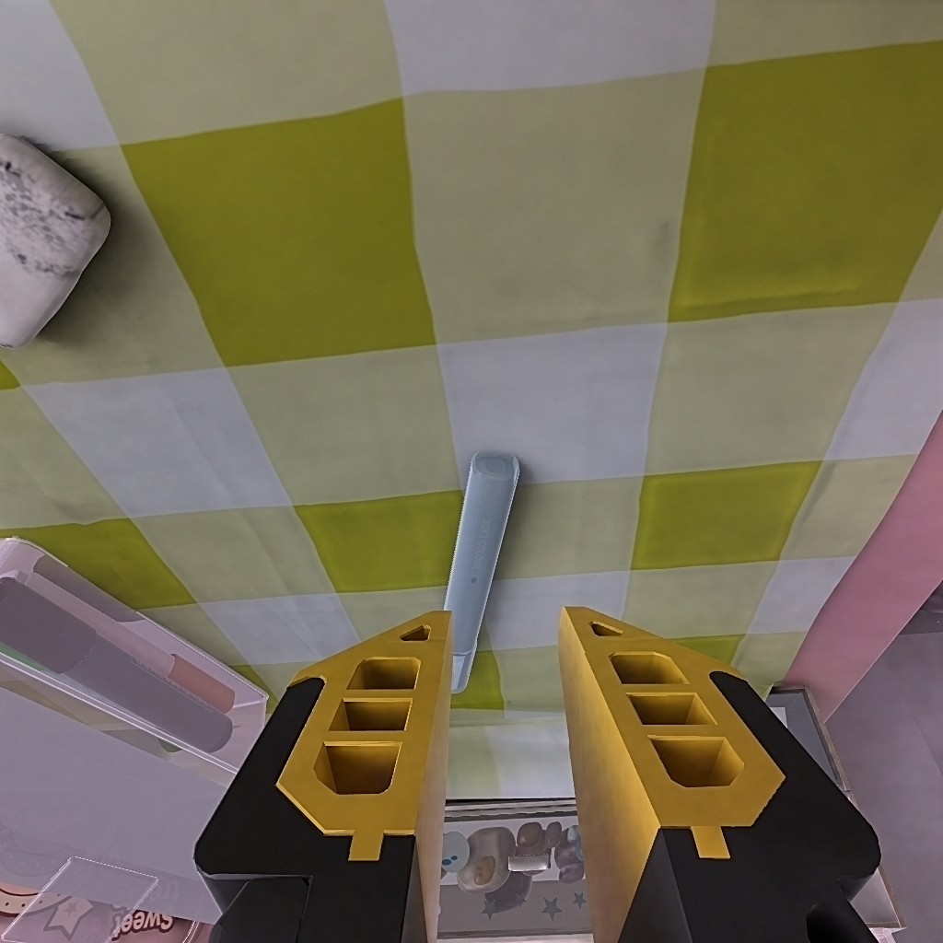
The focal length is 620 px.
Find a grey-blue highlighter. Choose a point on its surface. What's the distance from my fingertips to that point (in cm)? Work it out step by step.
Where the fingertips would meet: at (508, 630), depth ≈ 13.6 cm
Grey-blue highlighter: at (477, 574), depth ≈ 21.1 cm
Ahead = object depth - fingertip depth = 21.1 - 13.6 = 7.5 cm
Right of the fingertips ≈ -0.6 cm
Down from the fingertips ≈ 0.0 cm
Total distance = sqrt(ahead^2 + right^2 + down^2) = sqrt(7.5^2 + (-0.6)^2 + 0.0^2) = 7.5 cm
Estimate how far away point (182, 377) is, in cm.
16.1
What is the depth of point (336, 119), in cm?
11.8
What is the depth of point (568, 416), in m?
0.175
